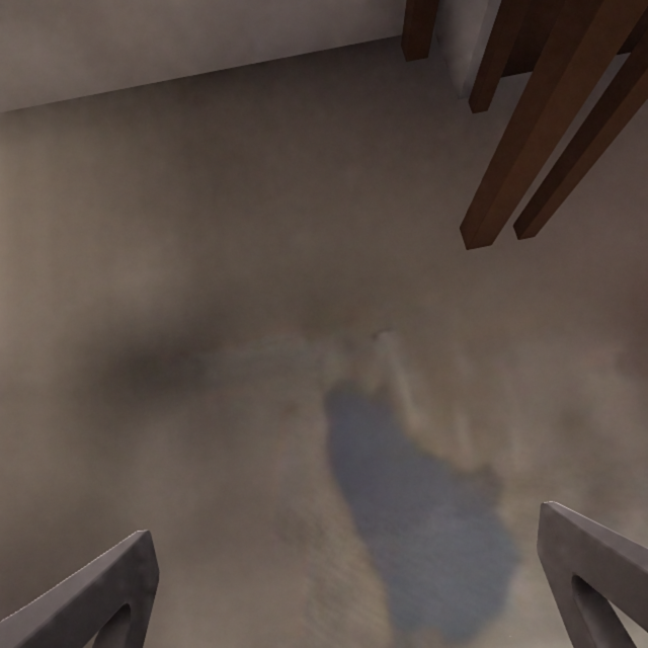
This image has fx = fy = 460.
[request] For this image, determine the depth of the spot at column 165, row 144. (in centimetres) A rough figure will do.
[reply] 116 centimetres from the camera.
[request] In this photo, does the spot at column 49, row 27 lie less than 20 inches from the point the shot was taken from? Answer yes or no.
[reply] No
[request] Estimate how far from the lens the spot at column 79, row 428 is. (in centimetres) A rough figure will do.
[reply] 96 centimetres.
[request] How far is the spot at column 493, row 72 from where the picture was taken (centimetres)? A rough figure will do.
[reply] It's 102 centimetres away.
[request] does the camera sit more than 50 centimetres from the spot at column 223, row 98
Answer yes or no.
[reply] Yes
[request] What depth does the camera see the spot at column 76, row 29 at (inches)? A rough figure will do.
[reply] The depth is 41 inches.
